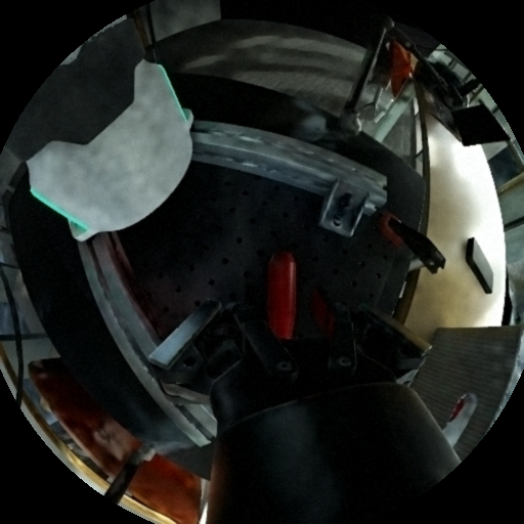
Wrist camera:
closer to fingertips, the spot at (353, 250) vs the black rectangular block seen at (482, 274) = spot at (353, 250)
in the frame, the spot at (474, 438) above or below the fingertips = below
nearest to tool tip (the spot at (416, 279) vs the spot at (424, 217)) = spot at (416, 279)
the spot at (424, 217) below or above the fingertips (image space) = above
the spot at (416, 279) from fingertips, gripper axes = right: 0.214 m, down: 0.013 m, forward: 0.051 m
